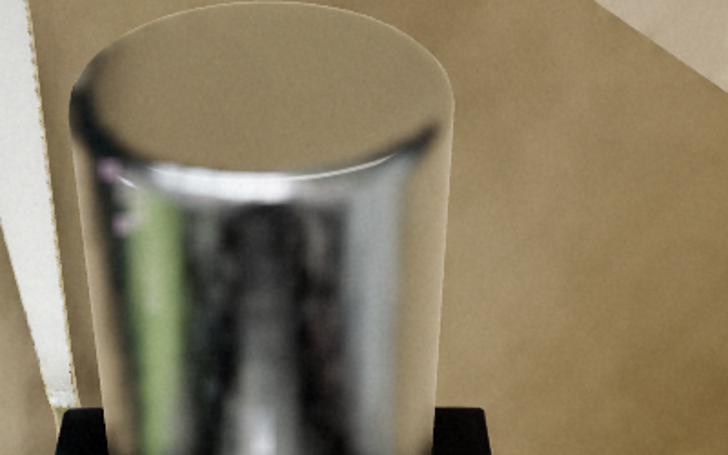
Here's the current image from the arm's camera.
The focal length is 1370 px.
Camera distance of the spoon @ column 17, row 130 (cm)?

22.7

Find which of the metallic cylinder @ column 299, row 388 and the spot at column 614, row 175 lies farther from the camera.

spot at column 614, row 175

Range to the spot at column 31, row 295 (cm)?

24.2

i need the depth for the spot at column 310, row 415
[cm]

10.8

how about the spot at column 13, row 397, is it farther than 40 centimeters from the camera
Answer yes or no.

No

